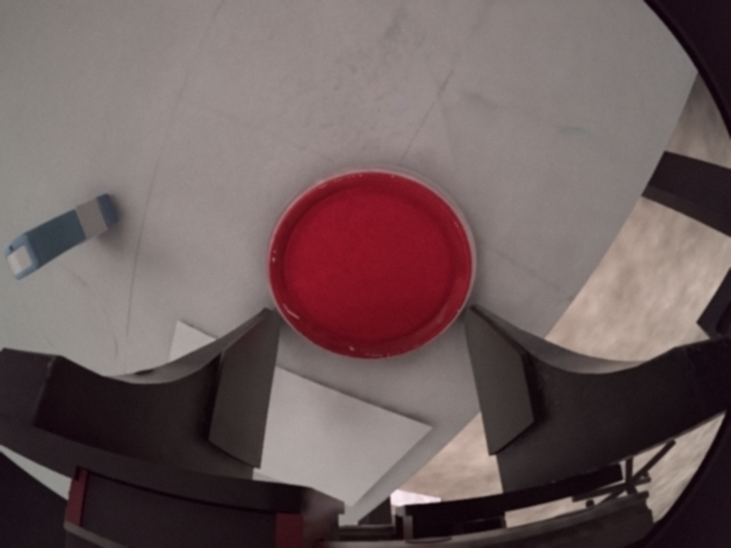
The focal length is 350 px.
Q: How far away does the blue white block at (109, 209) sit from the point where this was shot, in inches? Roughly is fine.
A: Roughly 5in.
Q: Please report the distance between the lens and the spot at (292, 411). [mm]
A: Estimated at 180mm.
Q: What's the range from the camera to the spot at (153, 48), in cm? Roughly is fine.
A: About 10cm from the camera.
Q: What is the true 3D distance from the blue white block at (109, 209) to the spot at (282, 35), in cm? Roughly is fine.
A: Estimated: 11cm.
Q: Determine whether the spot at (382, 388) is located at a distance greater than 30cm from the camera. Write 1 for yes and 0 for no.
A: 0
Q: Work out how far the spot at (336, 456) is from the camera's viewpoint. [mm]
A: I'd estimate 196mm.
